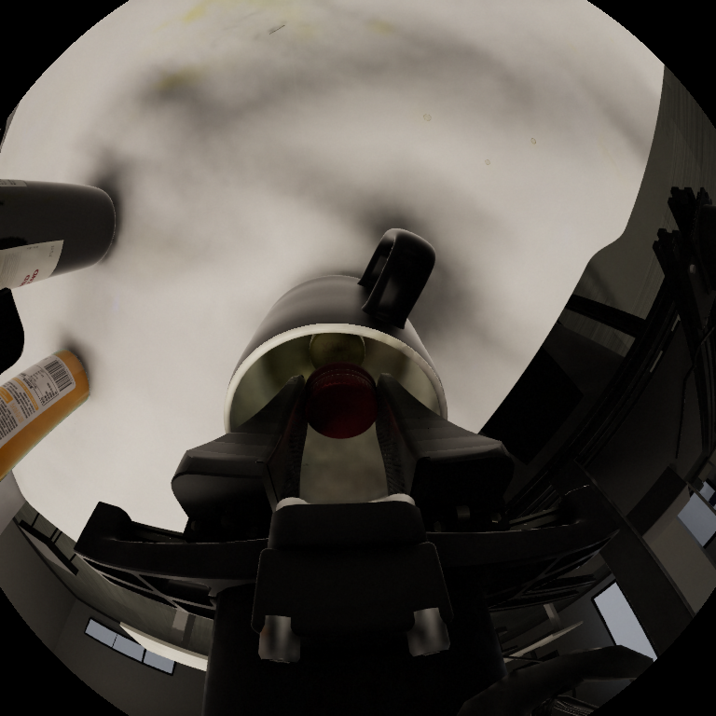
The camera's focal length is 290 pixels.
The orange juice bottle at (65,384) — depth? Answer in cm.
Around 14.9 centimetres.
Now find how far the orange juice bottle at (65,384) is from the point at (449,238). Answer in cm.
Around 30.3 centimetres.
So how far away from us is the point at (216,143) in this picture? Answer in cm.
Around 12.9 centimetres.
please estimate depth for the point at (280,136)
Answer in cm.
Around 13.2 centimetres.
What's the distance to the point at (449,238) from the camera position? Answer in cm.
Around 16.1 centimetres.
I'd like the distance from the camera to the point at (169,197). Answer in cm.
Around 13.8 centimetres.
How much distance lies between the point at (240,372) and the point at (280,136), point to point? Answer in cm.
Around 14.1 centimetres.
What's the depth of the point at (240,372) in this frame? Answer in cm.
Around 8.7 centimetres.
